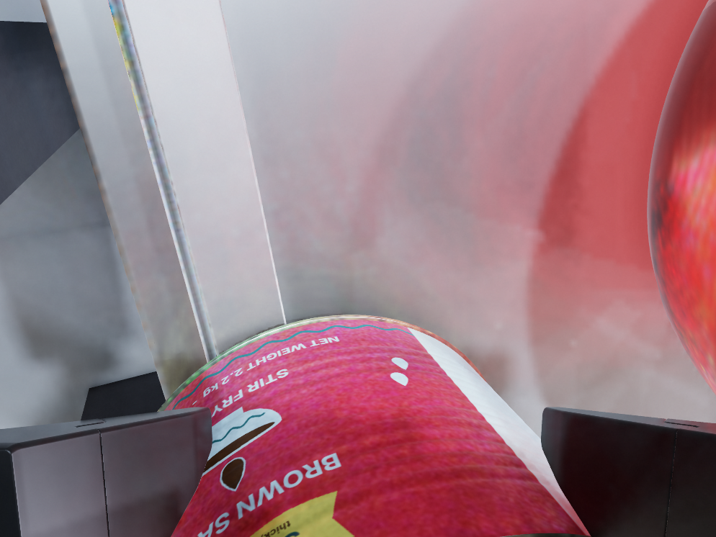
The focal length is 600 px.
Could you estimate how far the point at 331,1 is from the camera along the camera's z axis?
0.677 feet

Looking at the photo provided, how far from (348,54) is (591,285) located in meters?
0.156

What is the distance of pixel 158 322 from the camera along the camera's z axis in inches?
9.13

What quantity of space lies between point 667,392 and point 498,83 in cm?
19.8

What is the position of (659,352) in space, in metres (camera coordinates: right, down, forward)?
(0.155, 0.043, 0.308)

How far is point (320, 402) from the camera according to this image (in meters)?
0.165

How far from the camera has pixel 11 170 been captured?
52.4cm

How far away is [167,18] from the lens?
0.177m

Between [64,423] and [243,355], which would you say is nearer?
[64,423]

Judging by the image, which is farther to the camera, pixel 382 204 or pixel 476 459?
pixel 382 204

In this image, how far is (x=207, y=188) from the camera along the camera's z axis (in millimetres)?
200

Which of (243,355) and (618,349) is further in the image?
(618,349)

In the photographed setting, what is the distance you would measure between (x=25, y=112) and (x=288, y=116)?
0.511 m

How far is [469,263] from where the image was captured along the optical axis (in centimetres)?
25.9

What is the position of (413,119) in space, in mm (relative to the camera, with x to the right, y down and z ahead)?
(21, -57, 229)

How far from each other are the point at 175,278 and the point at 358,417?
0.346ft

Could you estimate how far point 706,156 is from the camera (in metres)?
0.181
